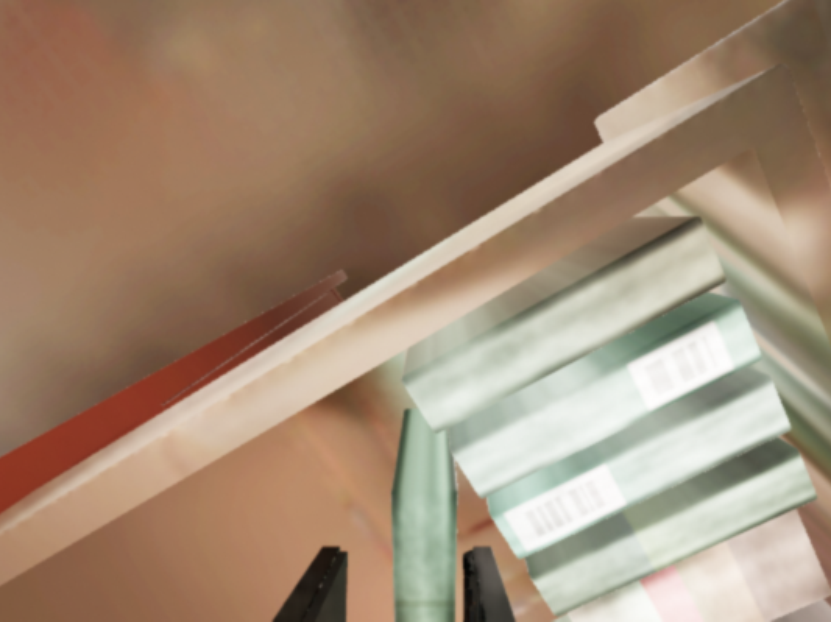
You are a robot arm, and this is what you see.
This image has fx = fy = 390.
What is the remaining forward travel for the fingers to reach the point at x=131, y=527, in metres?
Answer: 0.042 metres
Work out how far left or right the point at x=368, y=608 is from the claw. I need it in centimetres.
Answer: Left: 2.3 centimetres
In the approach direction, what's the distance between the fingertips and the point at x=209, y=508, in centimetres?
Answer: 3.9 centimetres
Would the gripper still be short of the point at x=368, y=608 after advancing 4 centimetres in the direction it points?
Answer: Yes
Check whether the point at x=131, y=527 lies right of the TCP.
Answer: No
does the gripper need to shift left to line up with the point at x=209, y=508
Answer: Yes
